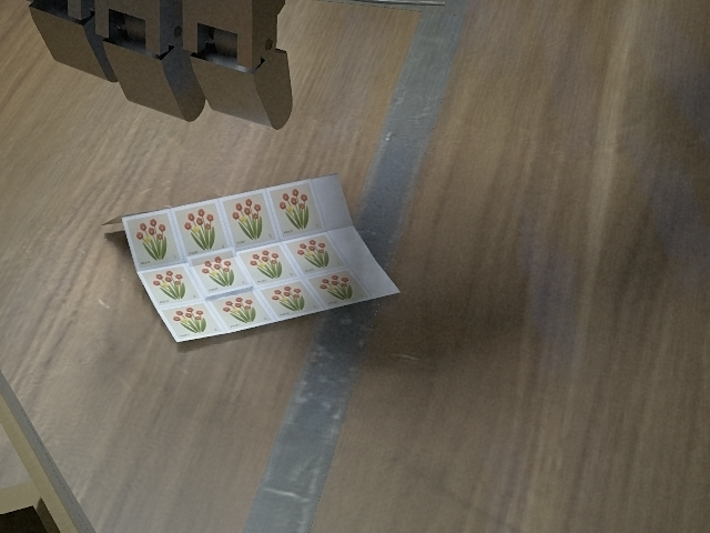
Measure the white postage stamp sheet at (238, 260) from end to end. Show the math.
Physical span ≈ 10.1 cm
Edges: (140, 280), (361, 237)
Span in pixels = √((361 - 140)² + (280 - 237)²) = 225 px
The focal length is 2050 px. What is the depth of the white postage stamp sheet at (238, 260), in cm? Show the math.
Distance = focal length · physical span / span in pixels = 2050 · 10.1 / 225 = 92.0 cm
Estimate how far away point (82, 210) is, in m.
0.927
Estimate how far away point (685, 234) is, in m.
0.919
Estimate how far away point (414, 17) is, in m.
1.099
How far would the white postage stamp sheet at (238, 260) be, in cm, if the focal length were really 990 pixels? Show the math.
Distance = focal length · physical span / span in pixels = 990 · 10.1 / 225 = 44.4 cm
